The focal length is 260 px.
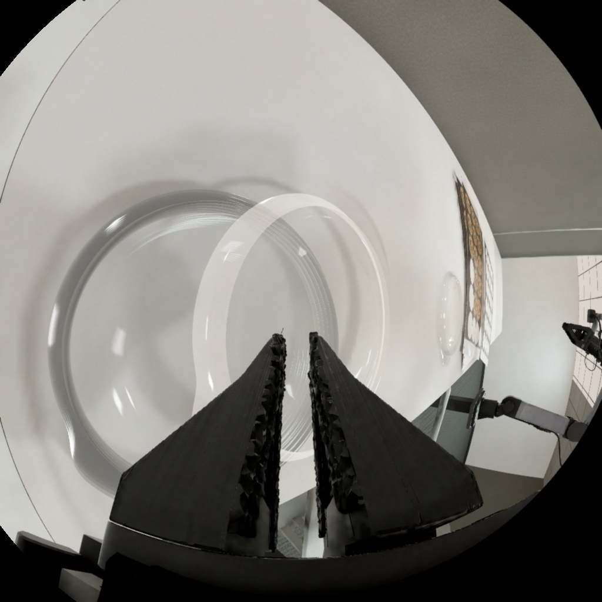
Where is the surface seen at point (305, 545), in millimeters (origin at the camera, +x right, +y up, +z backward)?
(8, -393, -284)

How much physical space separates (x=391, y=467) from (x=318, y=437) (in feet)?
0.15

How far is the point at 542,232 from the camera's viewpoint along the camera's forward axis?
927 mm

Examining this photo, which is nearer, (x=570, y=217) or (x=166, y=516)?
(x=166, y=516)

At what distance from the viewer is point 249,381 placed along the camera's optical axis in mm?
61

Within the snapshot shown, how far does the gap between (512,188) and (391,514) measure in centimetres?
103.1

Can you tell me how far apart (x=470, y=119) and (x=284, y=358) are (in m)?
0.65

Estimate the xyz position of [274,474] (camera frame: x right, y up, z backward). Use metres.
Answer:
(-0.008, -0.054, -0.068)

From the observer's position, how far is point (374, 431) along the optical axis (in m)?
0.04

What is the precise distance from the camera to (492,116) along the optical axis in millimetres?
354

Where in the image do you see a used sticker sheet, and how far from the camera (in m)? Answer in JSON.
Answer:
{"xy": [488, 320], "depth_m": 0.835}

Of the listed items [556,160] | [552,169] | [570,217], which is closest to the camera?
[556,160]

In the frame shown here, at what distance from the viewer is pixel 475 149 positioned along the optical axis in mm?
492

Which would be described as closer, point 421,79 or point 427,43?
point 427,43

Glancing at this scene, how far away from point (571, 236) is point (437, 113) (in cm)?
131.6

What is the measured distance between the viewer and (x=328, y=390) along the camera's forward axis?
58 mm

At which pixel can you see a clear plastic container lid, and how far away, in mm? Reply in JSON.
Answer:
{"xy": [449, 301], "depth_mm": 365}

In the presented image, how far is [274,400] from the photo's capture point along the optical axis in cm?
6.4

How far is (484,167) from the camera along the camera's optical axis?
565 mm
